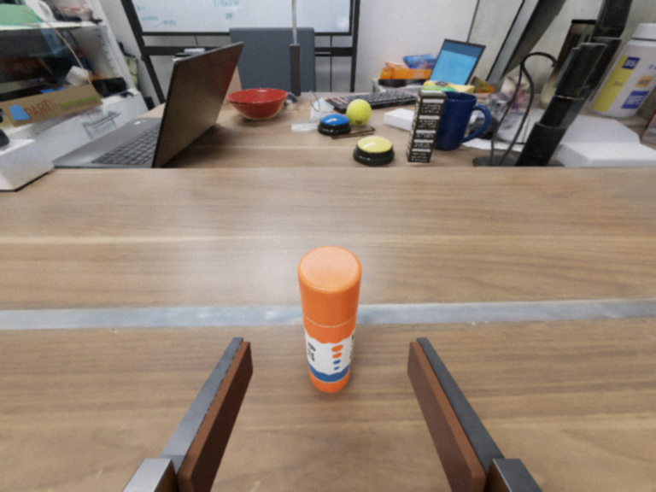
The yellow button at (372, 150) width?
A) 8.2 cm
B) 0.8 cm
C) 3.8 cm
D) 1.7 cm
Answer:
A)
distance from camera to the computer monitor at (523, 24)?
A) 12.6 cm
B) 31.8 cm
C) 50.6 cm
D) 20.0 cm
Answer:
C)
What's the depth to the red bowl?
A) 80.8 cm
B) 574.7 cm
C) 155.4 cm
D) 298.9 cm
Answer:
A)
